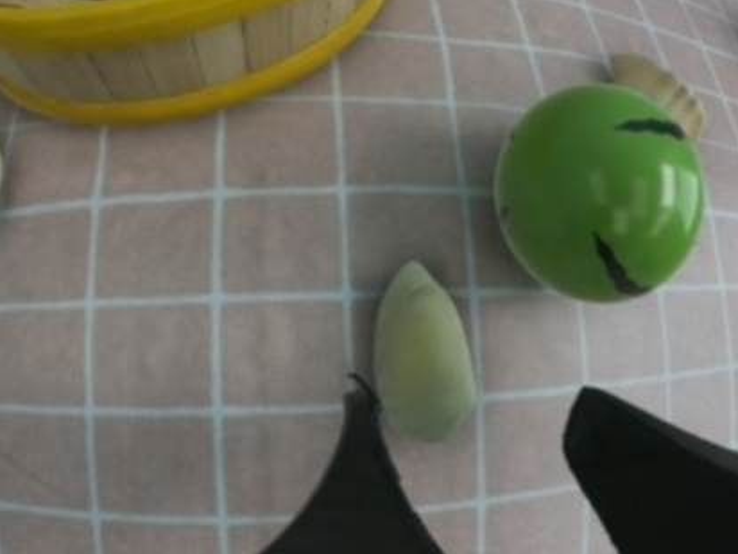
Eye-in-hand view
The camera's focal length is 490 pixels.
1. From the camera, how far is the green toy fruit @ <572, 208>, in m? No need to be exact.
~0.12 m
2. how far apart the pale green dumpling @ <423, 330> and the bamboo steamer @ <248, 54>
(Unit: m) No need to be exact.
~0.11 m
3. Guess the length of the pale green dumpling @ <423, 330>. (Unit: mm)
~58 mm
